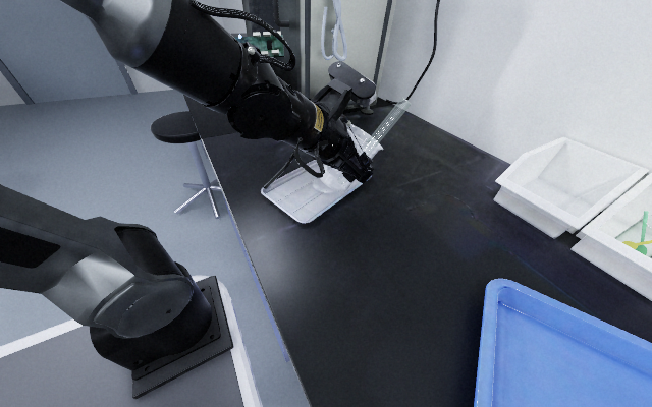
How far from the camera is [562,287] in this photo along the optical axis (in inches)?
15.67

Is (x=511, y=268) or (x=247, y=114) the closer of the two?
(x=247, y=114)

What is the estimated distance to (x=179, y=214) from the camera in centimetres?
151.9

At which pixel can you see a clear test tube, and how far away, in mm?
[390,120], 376 mm

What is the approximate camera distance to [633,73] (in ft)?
1.508

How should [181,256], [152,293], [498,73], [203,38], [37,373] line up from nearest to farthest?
[203,38]
[152,293]
[37,373]
[498,73]
[181,256]

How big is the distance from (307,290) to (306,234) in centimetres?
11.3

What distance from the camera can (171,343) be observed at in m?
0.258

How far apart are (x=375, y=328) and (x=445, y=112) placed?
2.532 ft

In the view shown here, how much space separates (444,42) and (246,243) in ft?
2.788

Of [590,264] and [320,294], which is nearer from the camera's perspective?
[320,294]

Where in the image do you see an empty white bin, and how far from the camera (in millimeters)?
(575, 179), 571 millimeters

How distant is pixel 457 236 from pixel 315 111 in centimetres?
38.5

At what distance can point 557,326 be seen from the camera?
1.118 ft

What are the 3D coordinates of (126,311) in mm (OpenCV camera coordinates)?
(-152, 83, 178)

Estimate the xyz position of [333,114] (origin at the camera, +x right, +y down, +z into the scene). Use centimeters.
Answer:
(0.9, -10.6, 27.9)

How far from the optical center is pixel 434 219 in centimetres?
50.1

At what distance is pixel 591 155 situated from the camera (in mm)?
535

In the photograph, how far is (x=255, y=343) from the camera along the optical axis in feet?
3.285
